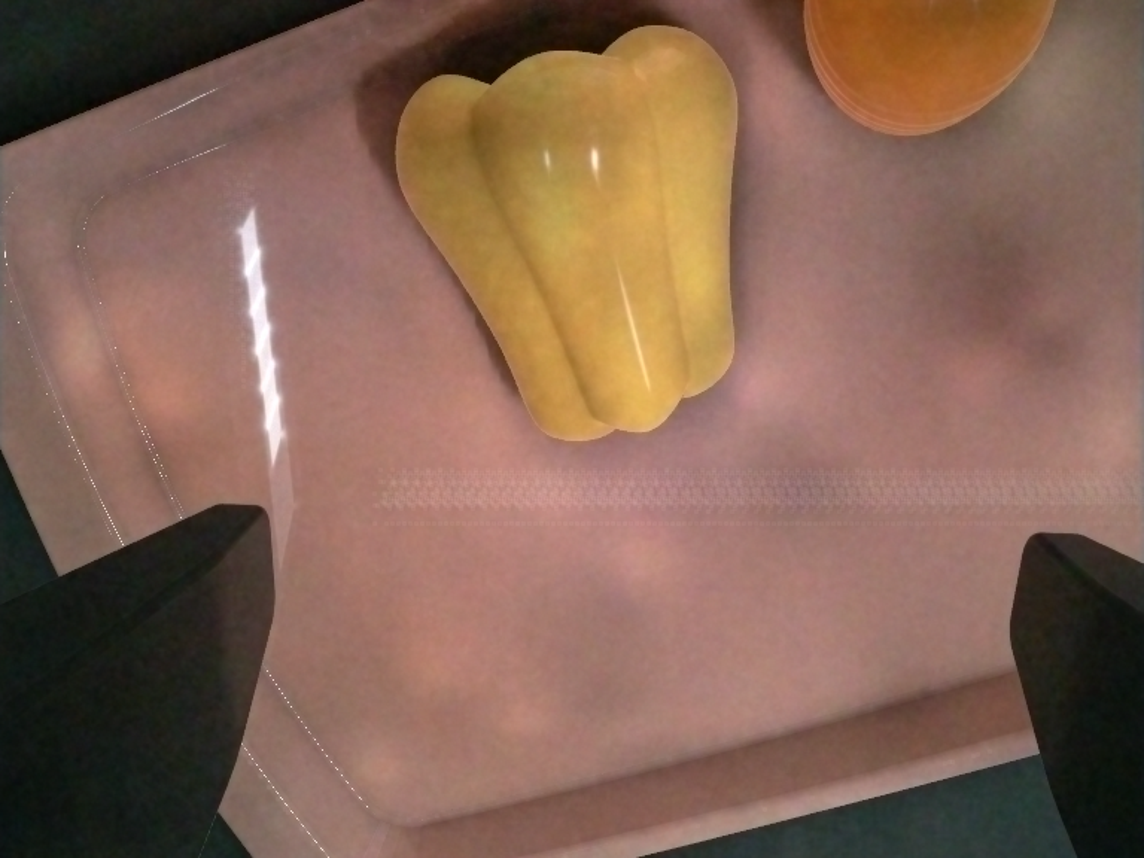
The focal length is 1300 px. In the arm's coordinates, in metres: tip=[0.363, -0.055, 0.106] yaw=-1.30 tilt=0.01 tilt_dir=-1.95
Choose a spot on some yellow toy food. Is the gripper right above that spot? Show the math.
Yellow toy food: at (636, 203)
Where the gripper would land: (625, 307)
Gap right in the image ≈ 0.001 m
Gap up in the image ≈ 0.014 m
Image right, in the arm's axes = (cos(yaw), sin(yaw)) = (cos(-1.30), sin(-1.30)) = (0.267, -0.964)
Image up, in the arm's axes = (-sin(yaw), cos(yaw)) = (0.964, 0.267)
Move = gap right × image right + gap up × image up = 0.001 × (0.267, -0.964) + 0.014 × (0.964, 0.267) = (0.014, 0.003) m
Target = tip + move = (0.363, -0.055) + (0.014, 0.003) = (0.377, -0.052) m
Distance to move = √(0.014² + 0.003²) = 0.014 m
Lined up (within 0.02 m)? 0.014 < 0.02, so yes
